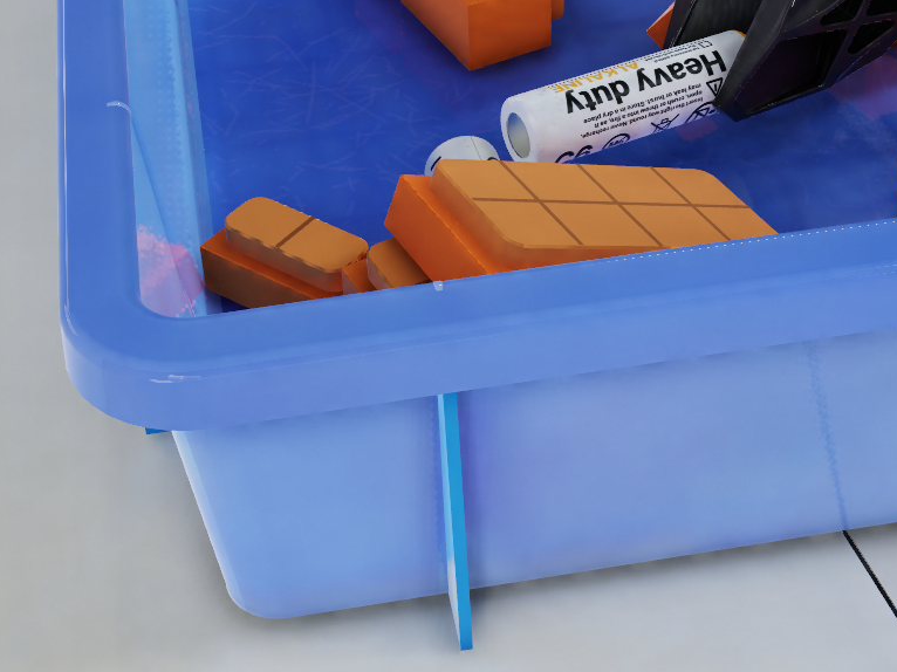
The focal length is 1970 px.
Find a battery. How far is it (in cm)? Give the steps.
Pixel: (536, 121)
Edge pixels: (617, 64), (640, 137)
Size in the image = √((640 − 617)² + (137 − 64)²) = 77 px
Actual size ≈ 1.4 cm
Depth = focal length × actual size / size in the image = 1970 × 1.4 / 77 = 35.8 cm
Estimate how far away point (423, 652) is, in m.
0.289
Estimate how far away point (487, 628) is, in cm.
29.2
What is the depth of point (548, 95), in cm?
34.9
